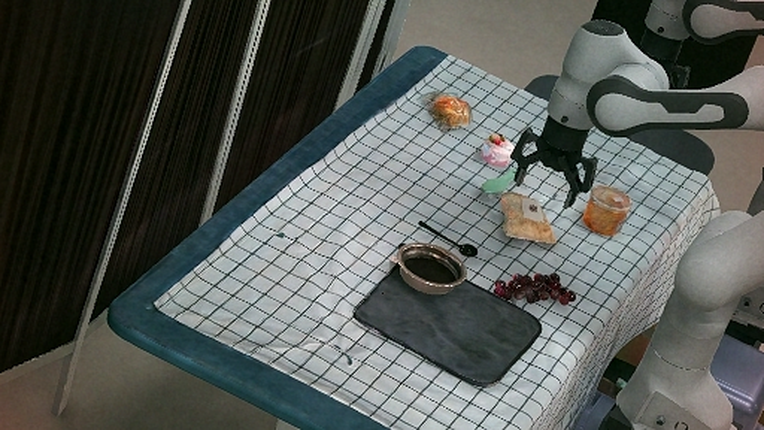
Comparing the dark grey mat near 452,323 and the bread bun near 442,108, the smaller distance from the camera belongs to the dark grey mat.
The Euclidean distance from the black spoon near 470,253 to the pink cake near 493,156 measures 0.4 meters.
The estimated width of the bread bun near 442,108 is 0.1 meters.
